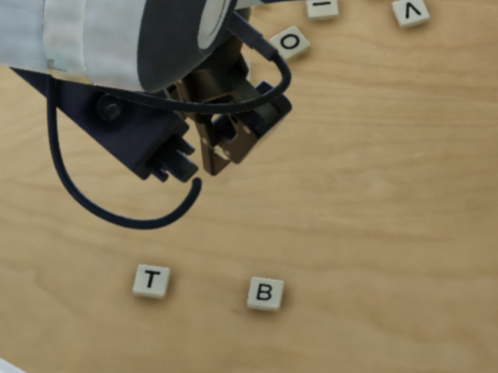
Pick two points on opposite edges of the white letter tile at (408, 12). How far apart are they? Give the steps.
Actual size ≈ 1.9 cm
Endpoints: (395, 16), (425, 7)
Size in the image = √((425 - 395)² + (16 - 7)²) = 31 px
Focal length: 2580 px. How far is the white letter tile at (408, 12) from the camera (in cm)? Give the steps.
Depth = focal length · actual size / size in the image = 2580 · 1.9 / 31 = 158.1 cm
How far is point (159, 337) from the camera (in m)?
1.456
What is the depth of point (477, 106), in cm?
153.1
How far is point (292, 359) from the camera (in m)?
1.444
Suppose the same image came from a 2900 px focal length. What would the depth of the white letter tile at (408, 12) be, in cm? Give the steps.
Depth = focal length · actual size / size in the image = 2900 · 1.9 / 31 = 177.7 cm
